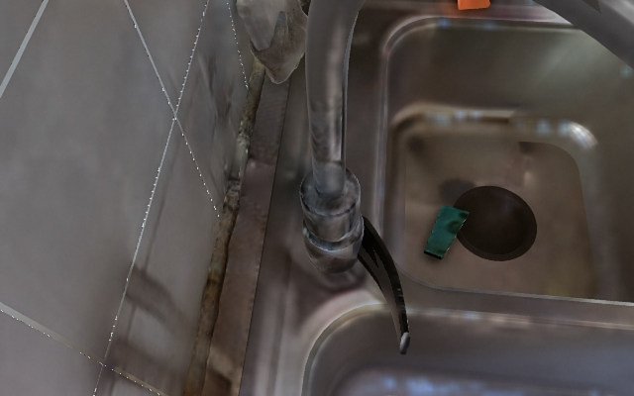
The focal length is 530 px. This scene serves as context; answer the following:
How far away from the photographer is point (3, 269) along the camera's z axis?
18.0 centimetres

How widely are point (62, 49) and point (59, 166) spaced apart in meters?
0.04

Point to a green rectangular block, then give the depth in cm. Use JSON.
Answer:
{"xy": [455, 219], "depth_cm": 63.3}

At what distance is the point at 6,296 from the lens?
18.3cm

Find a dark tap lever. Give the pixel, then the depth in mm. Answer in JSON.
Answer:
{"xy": [377, 255], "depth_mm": 391}

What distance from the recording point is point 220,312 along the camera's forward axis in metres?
0.43

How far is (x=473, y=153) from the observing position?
0.69 m

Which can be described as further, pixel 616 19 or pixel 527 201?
pixel 527 201

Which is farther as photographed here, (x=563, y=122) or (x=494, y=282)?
(x=563, y=122)

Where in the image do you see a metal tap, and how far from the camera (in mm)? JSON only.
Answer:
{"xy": [327, 187], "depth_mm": 326}

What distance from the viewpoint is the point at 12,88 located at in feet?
0.58

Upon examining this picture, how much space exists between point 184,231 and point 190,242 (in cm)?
1.7

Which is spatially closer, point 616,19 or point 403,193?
point 616,19

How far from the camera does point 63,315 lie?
0.22 meters

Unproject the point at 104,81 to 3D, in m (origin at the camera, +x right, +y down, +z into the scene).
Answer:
(-0.096, -0.053, 0.240)

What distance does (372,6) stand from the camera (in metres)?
0.59

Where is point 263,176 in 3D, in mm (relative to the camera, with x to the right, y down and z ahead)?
(-49, -20, 487)

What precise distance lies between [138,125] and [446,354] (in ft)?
1.22

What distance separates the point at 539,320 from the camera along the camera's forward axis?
420mm

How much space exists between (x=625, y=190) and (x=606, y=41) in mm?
585
